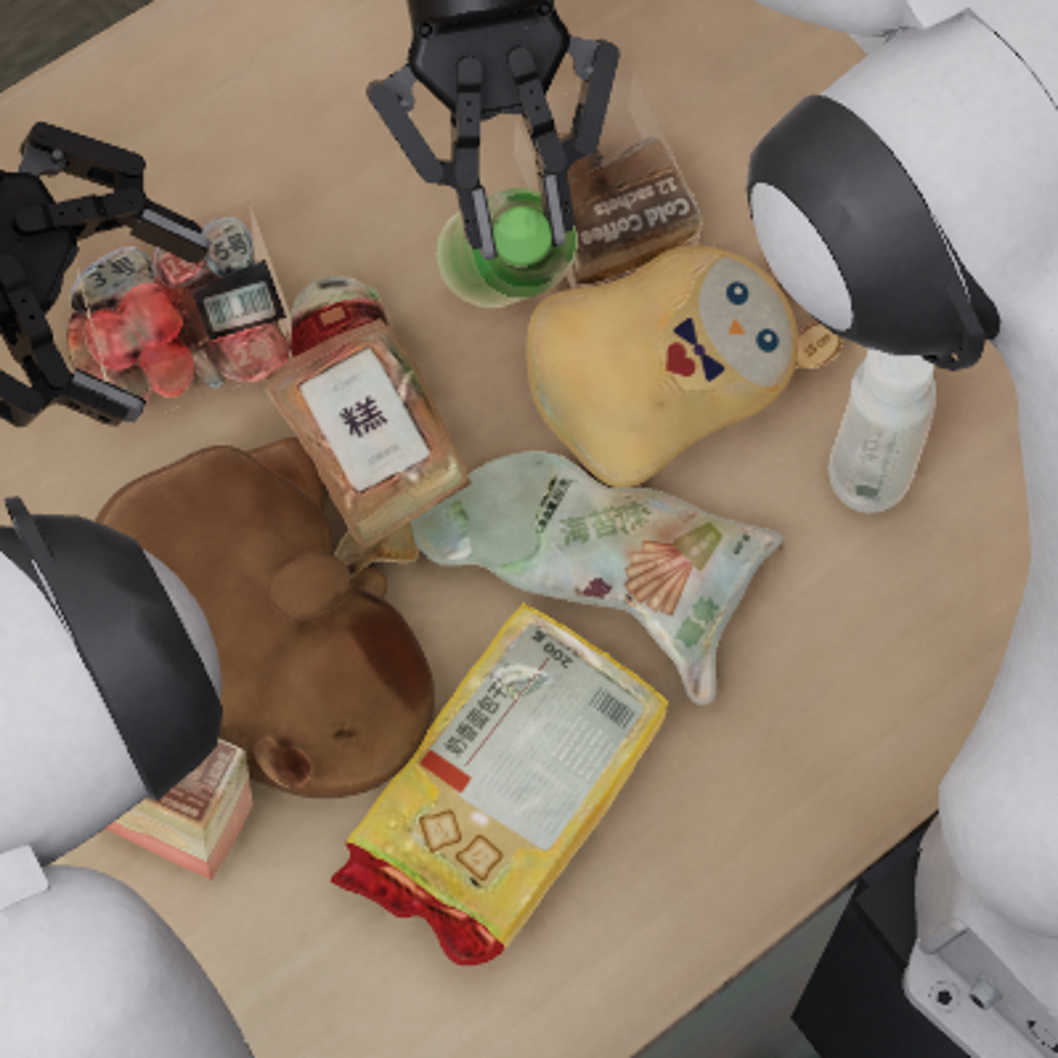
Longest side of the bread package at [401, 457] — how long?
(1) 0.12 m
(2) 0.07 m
(1)
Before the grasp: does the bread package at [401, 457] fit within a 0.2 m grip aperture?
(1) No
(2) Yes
(2)
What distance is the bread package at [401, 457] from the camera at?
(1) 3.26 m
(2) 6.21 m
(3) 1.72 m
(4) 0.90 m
(3)
